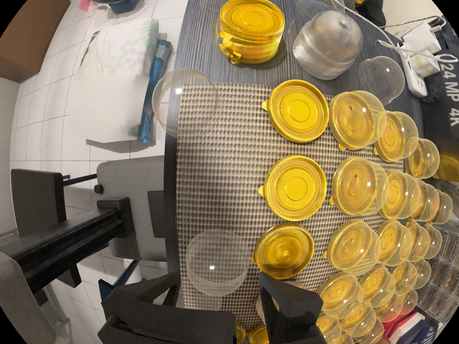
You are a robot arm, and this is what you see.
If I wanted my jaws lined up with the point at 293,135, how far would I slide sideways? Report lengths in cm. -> 7.4 centimetres right
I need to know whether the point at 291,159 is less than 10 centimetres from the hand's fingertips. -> no
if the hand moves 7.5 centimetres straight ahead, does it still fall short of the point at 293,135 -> no
